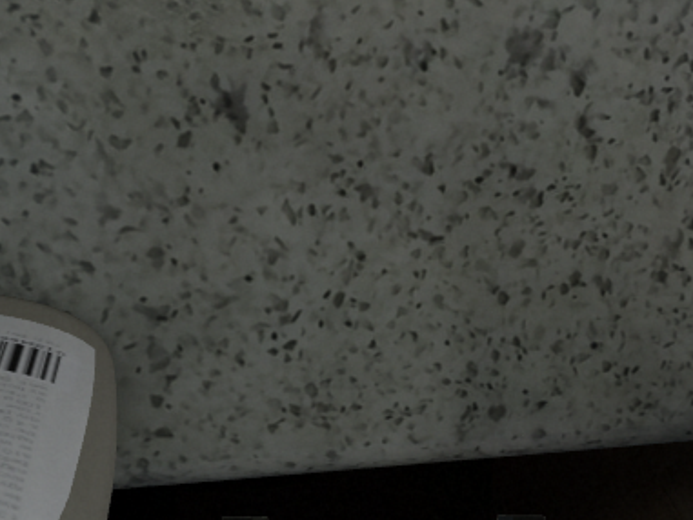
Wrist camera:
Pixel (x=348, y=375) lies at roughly 394 millimeters from the camera.
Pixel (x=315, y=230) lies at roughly 374 millimeters from the camera.
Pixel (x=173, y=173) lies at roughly 364 millimeters from the camera.
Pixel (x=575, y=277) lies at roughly 388 millimeters from the camera.
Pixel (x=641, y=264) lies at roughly 388 millimeters from the camera.
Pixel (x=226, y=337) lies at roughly 385 millimeters from the camera.
